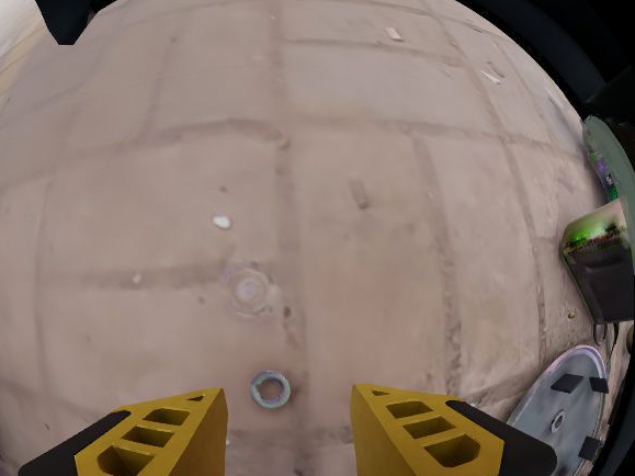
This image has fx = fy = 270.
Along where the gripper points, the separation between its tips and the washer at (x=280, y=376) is 4.7 centimetres.
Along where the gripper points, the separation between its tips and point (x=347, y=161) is 10.5 centimetres.
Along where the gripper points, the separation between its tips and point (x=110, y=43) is 19.1 centimetres.
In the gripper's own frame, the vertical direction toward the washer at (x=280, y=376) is down.
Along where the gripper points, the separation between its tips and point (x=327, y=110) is 12.4 centimetres.
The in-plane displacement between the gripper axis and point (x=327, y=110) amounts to 3.0 centimetres to the right and 12.4 centimetres up.
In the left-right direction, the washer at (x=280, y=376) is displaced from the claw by 0.4 centimetres to the left.
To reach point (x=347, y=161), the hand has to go right.
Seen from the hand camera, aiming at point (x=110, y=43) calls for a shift up.
